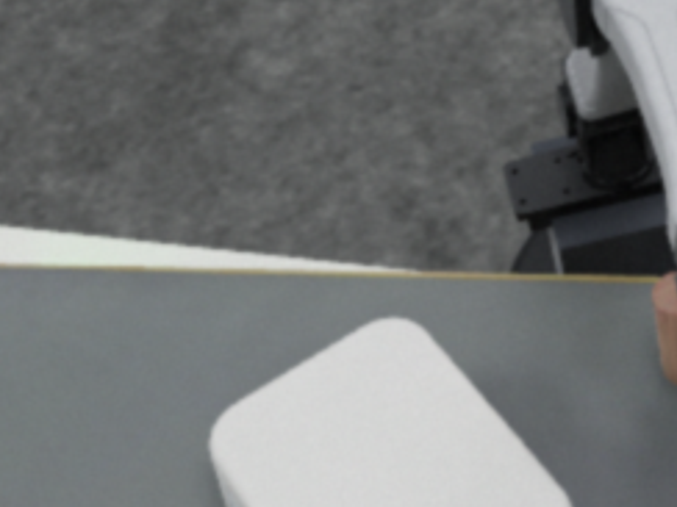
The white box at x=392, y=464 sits 4.1 feet from the camera.
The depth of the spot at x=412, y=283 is 4.8 feet.
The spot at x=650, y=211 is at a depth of 4.8 feet.
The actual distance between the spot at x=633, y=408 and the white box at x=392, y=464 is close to 0.7 feet.
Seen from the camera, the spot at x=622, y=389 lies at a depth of 4.4 feet.
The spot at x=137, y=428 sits 4.7 feet from the camera.
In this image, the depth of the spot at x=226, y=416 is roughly 4.3 feet.
